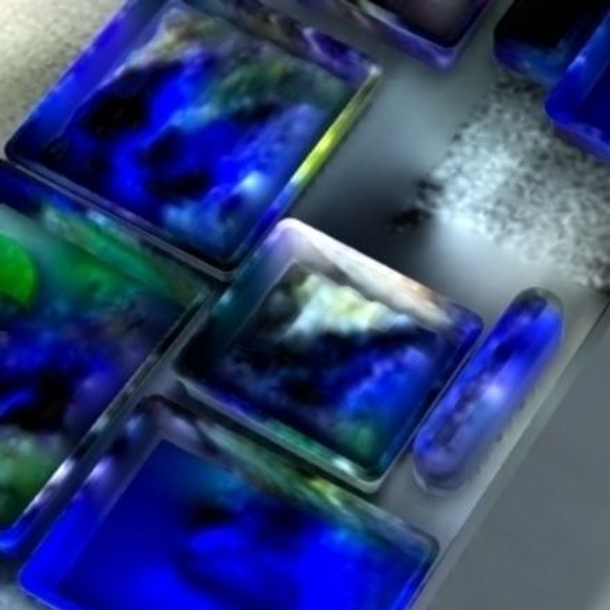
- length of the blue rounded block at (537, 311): 96 mm
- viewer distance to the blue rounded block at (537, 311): 904 mm
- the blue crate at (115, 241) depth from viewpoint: 936 mm
